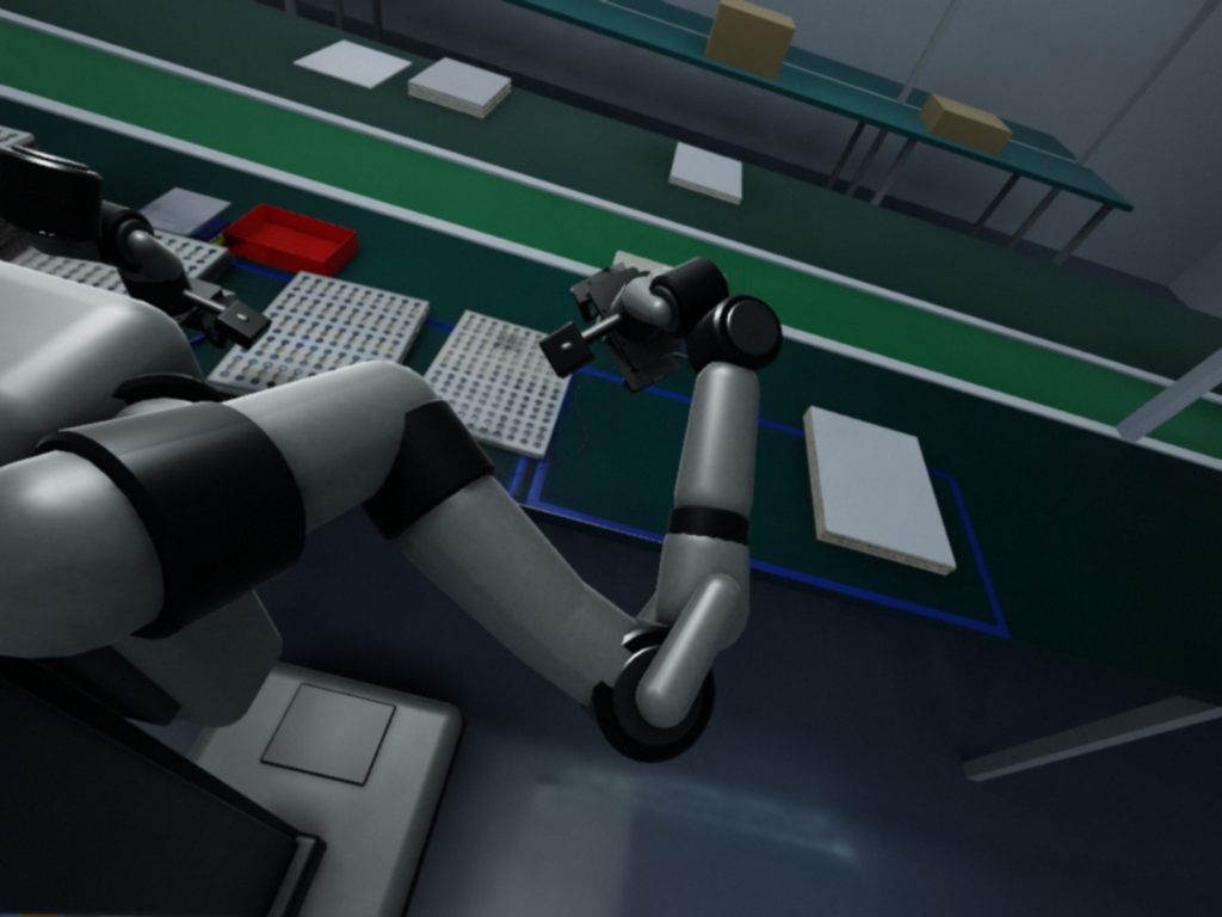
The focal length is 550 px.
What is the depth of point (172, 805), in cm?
49.0
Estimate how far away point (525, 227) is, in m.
1.357
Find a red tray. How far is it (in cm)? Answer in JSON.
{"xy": [326, 253], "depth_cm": 110.0}
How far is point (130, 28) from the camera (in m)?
1.545
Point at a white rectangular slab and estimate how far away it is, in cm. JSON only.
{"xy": [518, 354], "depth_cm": 103.7}
